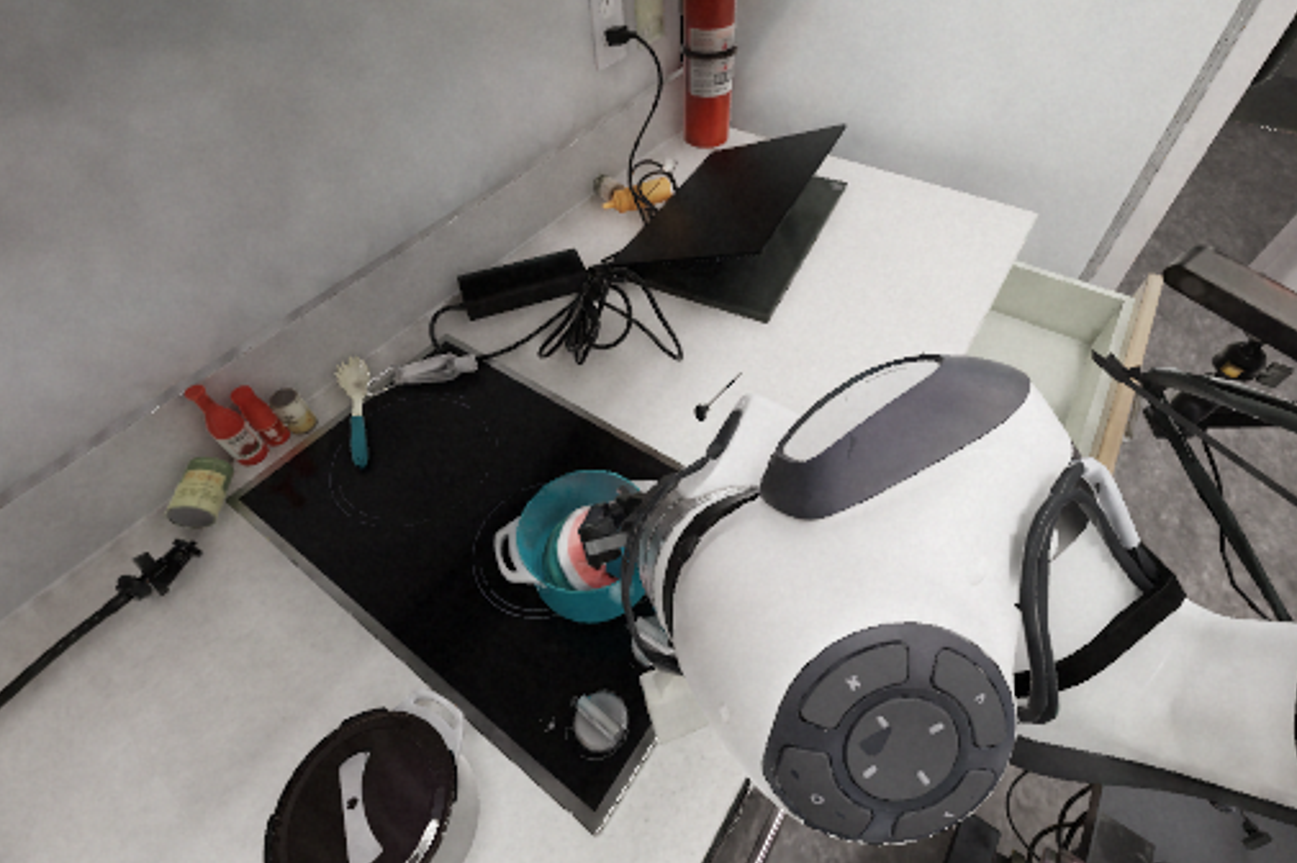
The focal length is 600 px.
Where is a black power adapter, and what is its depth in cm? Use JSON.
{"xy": [525, 286], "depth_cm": 79.8}
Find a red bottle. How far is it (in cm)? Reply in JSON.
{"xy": [237, 430], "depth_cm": 61.8}
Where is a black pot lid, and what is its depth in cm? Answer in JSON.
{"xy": [389, 794], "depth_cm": 37.5}
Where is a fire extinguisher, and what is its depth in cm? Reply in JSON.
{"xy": [712, 68], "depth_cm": 97.8}
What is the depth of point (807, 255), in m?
0.861
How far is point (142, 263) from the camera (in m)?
0.535
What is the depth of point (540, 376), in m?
0.729
